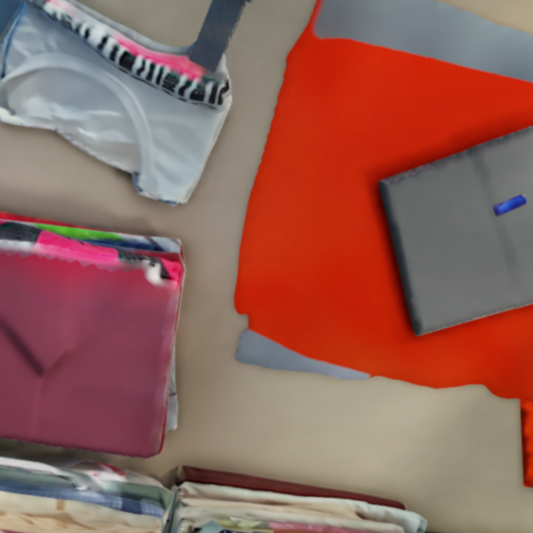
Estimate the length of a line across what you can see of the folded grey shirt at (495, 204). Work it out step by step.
Physical size ≈ 19.1 cm
Edges: (478, 144), (524, 306)
Size in the image = √((524 − 478)² + (306 − 144)²) = 168 px
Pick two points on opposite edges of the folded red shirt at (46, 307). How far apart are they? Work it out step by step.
Physical size ≈ 21.6 cm
Edges: (27, 442), (57, 233)
Size in the image = √((57 − 27)² + (442 − 233)²) = 211 px
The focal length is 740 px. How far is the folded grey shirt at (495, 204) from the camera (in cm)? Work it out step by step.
Depth = focal length × physical size ÷ size in the image = 740 × 19.1 ÷ 168 = 84.1 cm
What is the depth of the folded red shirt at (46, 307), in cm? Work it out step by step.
Depth = focal length × physical size ÷ size in the image = 740 × 21.6 ÷ 211 = 75.8 cm
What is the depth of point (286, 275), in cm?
83.8
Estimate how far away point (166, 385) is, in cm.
77.4
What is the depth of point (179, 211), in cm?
81.8
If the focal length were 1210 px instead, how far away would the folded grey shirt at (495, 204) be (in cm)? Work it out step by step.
Depth = focal length × physical size ÷ size in the image = 1210 × 19.1 ÷ 168 = 137.6 cm
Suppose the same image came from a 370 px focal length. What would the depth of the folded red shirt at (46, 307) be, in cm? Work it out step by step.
Depth = focal length × physical size ÷ size in the image = 370 × 21.6 ÷ 211 = 37.9 cm
